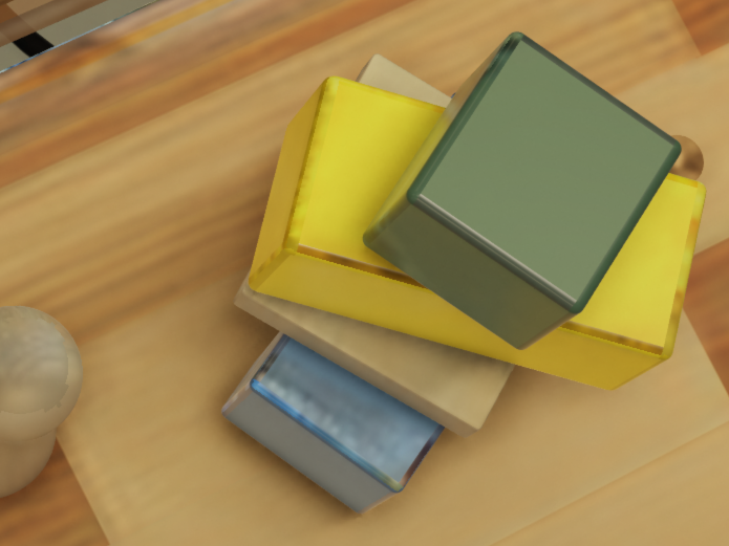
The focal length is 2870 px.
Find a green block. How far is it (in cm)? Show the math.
Location: (535, 196)
Opposite edges: (431, 130), (615, 256)
Apparent span = sqrt((615 - 431)^2 + (256 - 130)^2) = 223 px
True span: about 3.3 cm
Depth = focal length * true span / apparent span = 2870 * 3.3 / 223 = 42.5 cm
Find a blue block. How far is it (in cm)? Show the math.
Location: (359, 424)
Opposite edges: (250, 367), (411, 476)
Apparent span = sqrt((411 - 250)^2 + (476 - 367)^2) = 194 px
True span: about 3.1 cm
Depth = focal length * true span / apparent span = 2870 * 3.1 / 194 = 45.9 cm
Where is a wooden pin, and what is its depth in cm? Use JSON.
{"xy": [6, 389], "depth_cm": 40.6}
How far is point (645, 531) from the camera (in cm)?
48.6
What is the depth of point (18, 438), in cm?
41.3
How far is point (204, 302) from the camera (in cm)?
47.7
